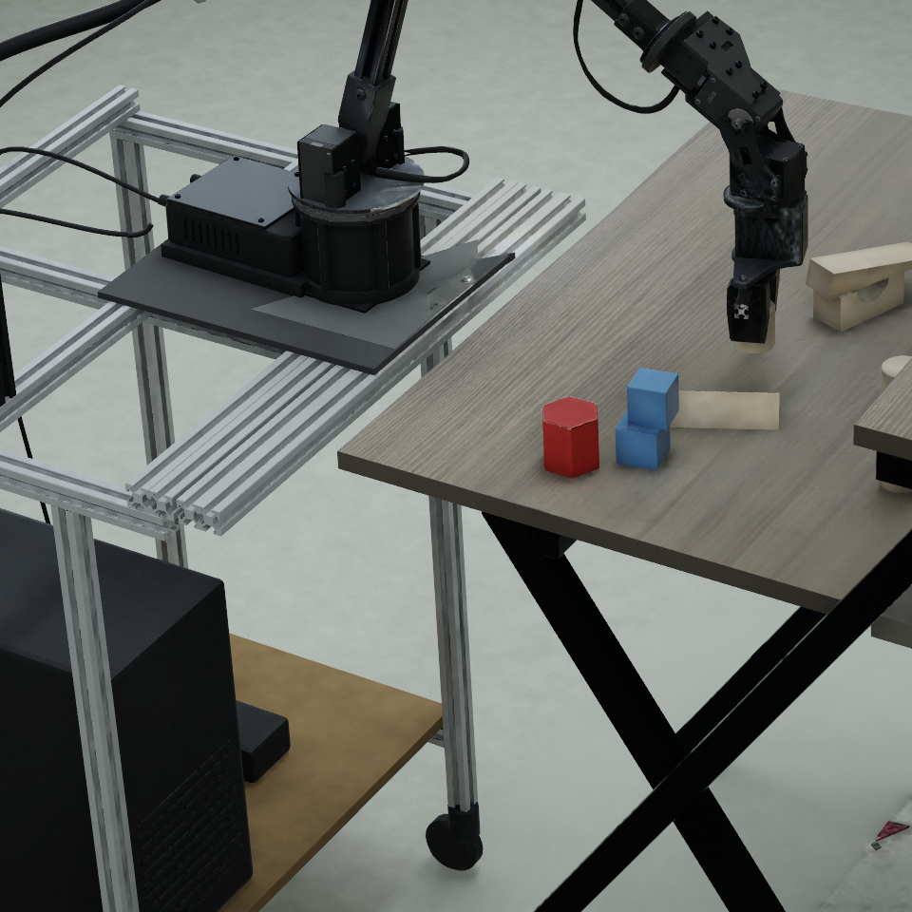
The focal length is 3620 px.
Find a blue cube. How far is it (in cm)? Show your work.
Pixel: (657, 403)
Endpoints: (648, 427), (657, 370)
Span in pixels = √((657 - 648)² + (427 - 370)²) = 58 px
Physical span ≈ 3.9 cm
Depth = focal length × physical span / span in pixels = 3620 × 3.9 / 58 = 243.4 cm
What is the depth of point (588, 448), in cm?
246.2
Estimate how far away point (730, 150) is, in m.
2.450
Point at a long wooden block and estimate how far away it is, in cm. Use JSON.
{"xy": [897, 259], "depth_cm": 261.4}
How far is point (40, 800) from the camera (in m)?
2.843
